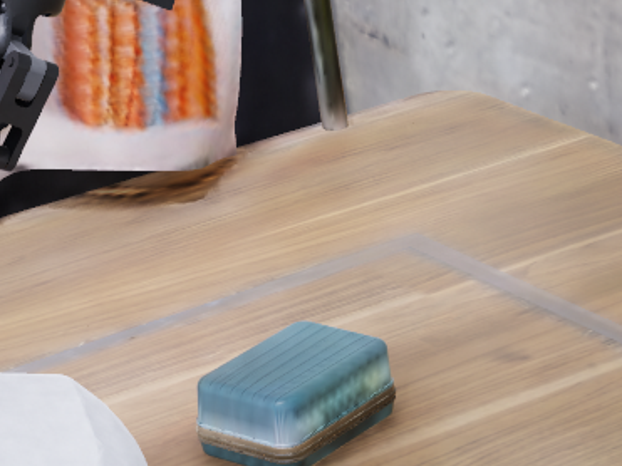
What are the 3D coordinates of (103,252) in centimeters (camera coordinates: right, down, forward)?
(-15.0, 1.4, 200.1)

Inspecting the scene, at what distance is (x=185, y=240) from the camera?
2.010 meters

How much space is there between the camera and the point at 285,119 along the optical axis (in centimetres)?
225.8

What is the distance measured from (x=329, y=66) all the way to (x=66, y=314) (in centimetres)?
38.4

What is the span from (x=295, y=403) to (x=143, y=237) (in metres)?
0.421

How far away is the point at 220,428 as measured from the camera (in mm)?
1658

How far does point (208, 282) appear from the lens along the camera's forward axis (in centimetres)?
193.2

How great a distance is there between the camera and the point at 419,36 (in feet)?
7.665

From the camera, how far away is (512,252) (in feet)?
6.363

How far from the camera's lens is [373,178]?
6.880ft

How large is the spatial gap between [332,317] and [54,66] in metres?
0.540

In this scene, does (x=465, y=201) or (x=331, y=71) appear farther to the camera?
(x=331, y=71)

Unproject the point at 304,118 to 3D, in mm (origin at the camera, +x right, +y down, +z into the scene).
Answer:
(-5, -94, 2270)

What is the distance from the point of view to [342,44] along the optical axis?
96.40 inches

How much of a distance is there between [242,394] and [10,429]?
80.9 cm

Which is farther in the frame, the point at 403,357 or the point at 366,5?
the point at 366,5

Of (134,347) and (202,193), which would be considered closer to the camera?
(134,347)
